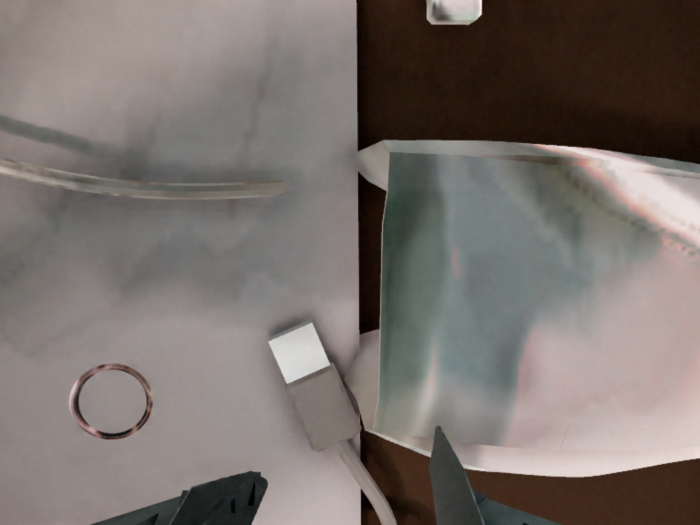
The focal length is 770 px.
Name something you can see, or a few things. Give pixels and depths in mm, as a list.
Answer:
- pale flat packet (569, 300): 158 mm
- grey usb cable (306, 384): 196 mm

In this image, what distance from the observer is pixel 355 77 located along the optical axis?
0.198 m

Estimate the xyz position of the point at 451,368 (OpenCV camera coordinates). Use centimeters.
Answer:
(2.1, 2.2, 15.7)

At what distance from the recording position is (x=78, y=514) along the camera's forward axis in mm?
200

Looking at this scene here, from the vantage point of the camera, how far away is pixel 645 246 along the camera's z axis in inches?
6.35

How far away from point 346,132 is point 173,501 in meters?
0.117

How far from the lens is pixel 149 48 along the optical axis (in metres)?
0.190

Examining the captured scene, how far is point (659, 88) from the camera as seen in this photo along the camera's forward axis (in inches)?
8.81

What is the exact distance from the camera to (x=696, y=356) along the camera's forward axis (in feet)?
0.537

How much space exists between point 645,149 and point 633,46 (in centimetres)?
3.0

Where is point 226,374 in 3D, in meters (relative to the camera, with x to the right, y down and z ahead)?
(-0.032, 0.029, 0.201)

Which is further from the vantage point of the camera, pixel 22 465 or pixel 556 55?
pixel 556 55

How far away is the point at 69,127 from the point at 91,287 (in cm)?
4.0

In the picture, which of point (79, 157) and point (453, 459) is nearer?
point (453, 459)

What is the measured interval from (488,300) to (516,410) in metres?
0.023

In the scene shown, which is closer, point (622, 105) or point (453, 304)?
point (453, 304)

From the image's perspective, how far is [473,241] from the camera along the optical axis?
6.16 inches

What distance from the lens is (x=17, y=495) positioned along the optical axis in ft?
0.646
